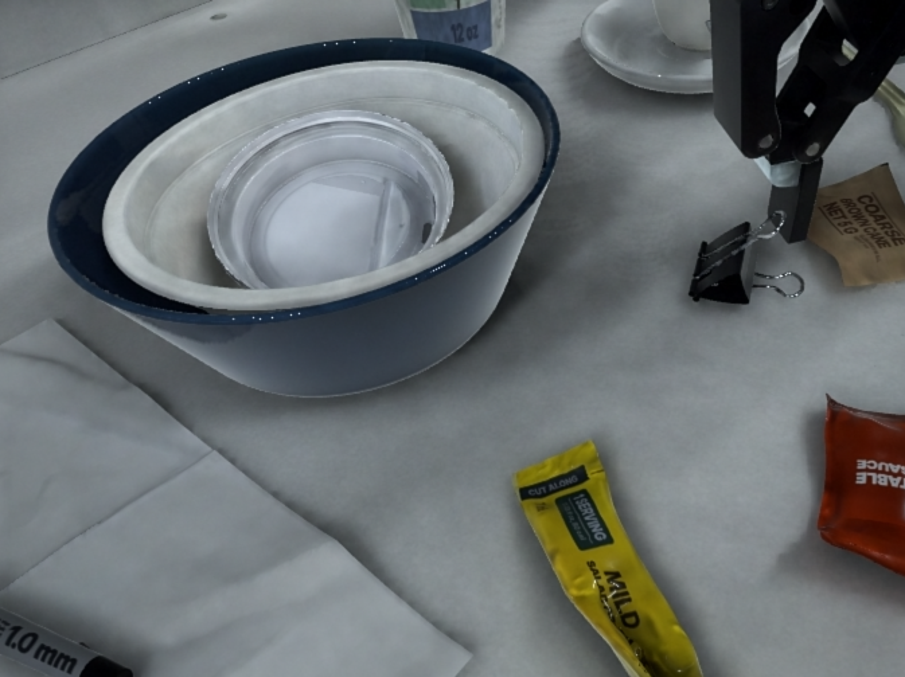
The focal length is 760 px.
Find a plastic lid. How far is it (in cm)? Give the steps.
Pixel: (284, 246)
Endpoints: (207, 226), (447, 166)
Span in pixels = √((447 − 207)² + (226 − 166)²) = 247 px
True span ≈ 9.3 cm
Depth = focal length × true span ÷ span in pixels = 760 × 9.3 ÷ 247 = 28.6 cm
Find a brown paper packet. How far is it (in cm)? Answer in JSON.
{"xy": [884, 249], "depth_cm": 30.0}
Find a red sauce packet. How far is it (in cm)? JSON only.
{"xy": [857, 515], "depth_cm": 22.0}
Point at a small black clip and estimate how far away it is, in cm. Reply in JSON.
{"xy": [721, 254], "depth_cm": 29.7}
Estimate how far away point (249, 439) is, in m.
0.268
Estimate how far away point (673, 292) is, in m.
0.301
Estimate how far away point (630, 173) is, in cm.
35.9
